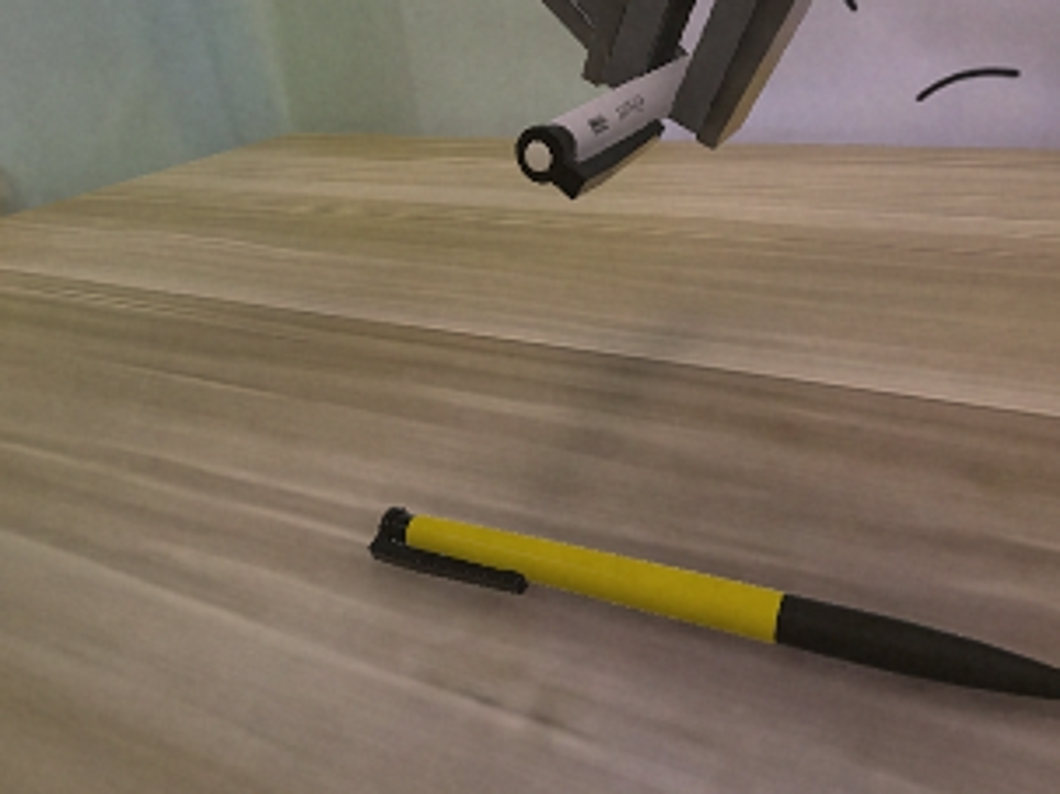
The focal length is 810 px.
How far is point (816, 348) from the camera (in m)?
0.26
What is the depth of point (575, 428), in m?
0.23
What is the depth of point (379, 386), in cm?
25.6
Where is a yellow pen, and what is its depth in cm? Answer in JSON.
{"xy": [467, 543], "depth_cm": 17.2}
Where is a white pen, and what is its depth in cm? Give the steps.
Pixel: (624, 117)
Endpoints: (599, 98), (629, 163)
Size in the image = √((629 - 599)² + (163 - 98)²) = 72 px
Physical size ≈ 1.3 cm
Depth = focal length × physical size / size in the image = 810 × 1.3 / 72 = 14.6 cm
